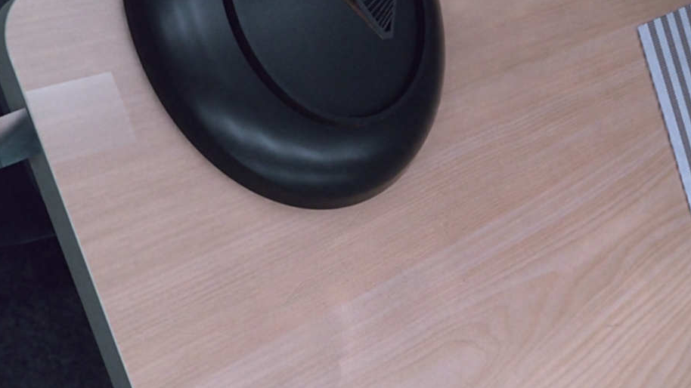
- Find the difference in distance from the camera, pixel (372, 313) versus pixel (172, 54). Report lengths in millimetres.
- 76mm.
- please estimate depth for pixel (237, 131)
Report lengths in millimetres.
- Roughly 427mm.
- For this image, determine the depth of pixel (240, 333). Report lengths in millimetres.
- Maybe 433mm.
- How far is pixel (237, 131) from pixel (372, 313)? Report lengths in millimetres.
- I'd say 128mm.
- 670mm — is pixel (176, 150) closer than that to the camera? Write 1 for yes and 0 for no.
- 1
